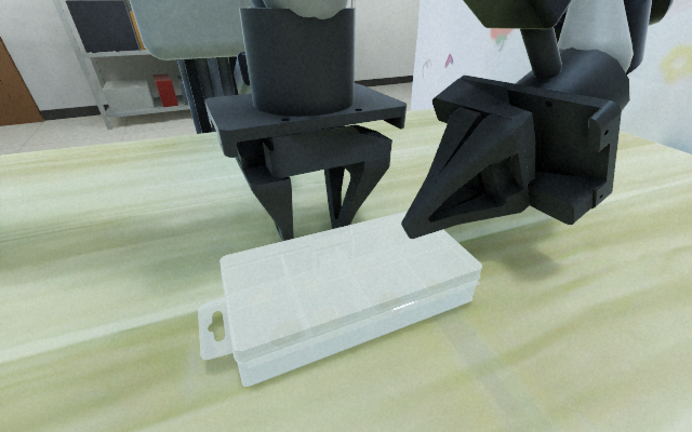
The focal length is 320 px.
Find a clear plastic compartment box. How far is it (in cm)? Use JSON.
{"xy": [305, 277], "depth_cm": 17.1}
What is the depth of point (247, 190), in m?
0.300
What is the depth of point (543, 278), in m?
0.212
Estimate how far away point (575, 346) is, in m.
0.171
